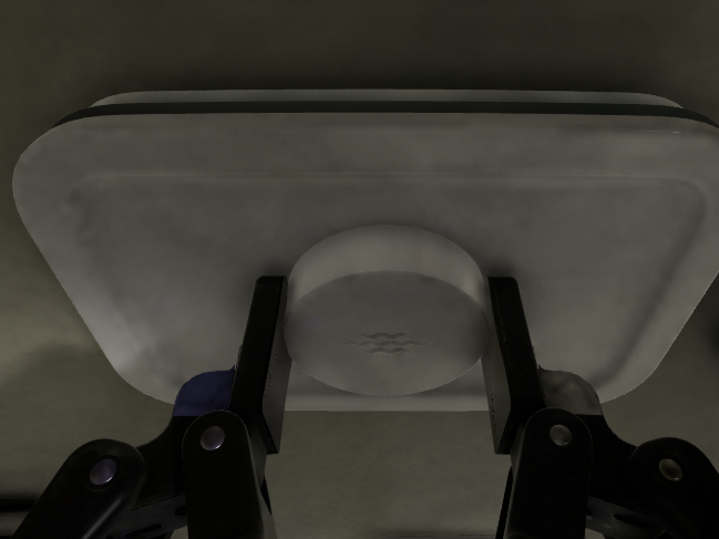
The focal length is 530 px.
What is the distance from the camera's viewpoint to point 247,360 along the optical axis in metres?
0.114

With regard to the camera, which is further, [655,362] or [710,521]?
[655,362]

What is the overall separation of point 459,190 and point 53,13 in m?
0.101

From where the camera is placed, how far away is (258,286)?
0.129m

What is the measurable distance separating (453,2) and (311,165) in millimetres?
52

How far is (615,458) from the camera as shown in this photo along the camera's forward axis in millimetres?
100

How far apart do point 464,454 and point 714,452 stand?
0.129 meters

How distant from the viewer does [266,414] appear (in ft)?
0.365

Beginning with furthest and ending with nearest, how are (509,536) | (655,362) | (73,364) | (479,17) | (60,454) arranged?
(60,454), (73,364), (655,362), (479,17), (509,536)

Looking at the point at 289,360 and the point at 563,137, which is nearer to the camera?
the point at 563,137

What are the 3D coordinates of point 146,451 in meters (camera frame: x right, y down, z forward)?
(-0.041, 0.035, 0.105)

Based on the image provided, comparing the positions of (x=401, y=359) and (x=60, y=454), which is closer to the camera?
(x=401, y=359)

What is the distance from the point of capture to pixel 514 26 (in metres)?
0.121

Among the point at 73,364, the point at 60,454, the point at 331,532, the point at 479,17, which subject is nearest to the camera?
the point at 479,17

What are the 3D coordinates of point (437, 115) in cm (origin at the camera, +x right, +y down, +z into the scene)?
(1.5, -3.0, 10.2)

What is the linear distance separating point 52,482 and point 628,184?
0.123 meters

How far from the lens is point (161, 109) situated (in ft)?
0.362

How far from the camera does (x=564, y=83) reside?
13.0 centimetres

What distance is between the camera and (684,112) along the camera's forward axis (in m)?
0.106

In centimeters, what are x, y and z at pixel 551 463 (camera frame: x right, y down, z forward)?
(3.4, 3.4, 9.4)

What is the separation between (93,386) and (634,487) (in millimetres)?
215

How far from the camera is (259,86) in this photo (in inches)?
5.27
